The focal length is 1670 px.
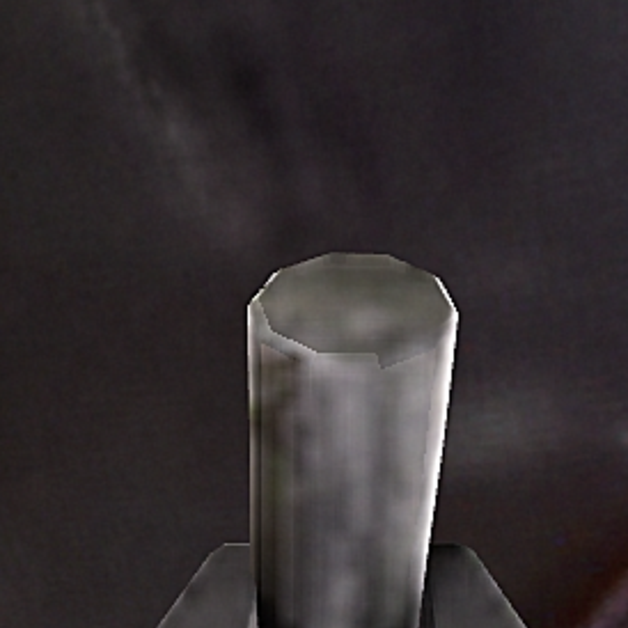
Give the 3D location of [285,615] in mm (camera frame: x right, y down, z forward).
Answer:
(-2, 18, 103)

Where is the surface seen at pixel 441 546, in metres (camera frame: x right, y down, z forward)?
(0.008, 0.015, 0.111)

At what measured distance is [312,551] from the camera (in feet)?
0.322

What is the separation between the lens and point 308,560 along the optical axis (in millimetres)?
99

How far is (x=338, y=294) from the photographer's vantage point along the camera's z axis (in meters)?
0.094

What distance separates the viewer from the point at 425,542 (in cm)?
10.3

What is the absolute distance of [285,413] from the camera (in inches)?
3.66

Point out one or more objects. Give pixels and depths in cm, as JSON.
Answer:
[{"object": "grey tapered rod", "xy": [365, 445], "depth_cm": 9.3}]

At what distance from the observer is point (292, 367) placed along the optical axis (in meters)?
0.091

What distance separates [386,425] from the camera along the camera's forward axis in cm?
9.2

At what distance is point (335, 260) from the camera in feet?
0.316
